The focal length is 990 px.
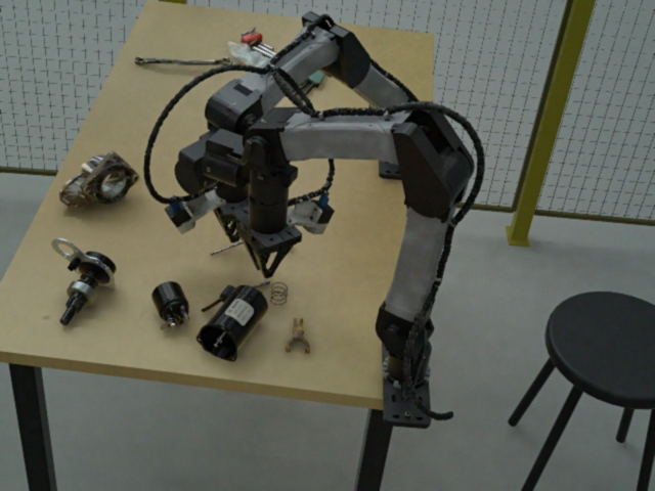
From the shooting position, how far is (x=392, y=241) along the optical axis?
1790 millimetres

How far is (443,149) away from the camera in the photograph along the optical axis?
1.300 metres

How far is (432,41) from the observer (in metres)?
2.392

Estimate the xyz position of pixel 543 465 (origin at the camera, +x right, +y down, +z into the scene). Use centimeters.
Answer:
(47.0, 47.8, 215.3)

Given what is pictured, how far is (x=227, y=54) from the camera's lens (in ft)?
7.385

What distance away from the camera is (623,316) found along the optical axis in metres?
2.123

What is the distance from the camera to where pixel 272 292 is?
5.441 ft

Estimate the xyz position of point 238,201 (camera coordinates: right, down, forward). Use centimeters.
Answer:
(-14.5, -7.3, 163.0)

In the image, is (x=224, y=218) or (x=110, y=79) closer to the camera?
(x=224, y=218)

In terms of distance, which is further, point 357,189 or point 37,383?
point 357,189

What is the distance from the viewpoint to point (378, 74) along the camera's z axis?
1773 mm

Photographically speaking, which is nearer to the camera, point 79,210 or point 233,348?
point 233,348

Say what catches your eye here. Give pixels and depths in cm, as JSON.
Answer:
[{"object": "red tool holder", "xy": [267, 51], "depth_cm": 225.7}, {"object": "black motor housing", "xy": [226, 340], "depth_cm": 153.6}, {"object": "starter gear assembly", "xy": [100, 267], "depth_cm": 158.2}, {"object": "black solenoid", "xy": [171, 307], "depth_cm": 154.9}, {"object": "long silver ring spanner", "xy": [199, 62], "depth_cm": 216.9}, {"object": "brown shift fork lever", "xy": [298, 338], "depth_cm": 156.2}]

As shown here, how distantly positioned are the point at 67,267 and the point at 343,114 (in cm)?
61.0

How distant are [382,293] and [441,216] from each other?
414mm

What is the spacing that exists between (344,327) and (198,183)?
1.091 feet

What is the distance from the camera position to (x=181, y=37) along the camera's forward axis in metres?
2.293

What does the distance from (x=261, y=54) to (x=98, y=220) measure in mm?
673
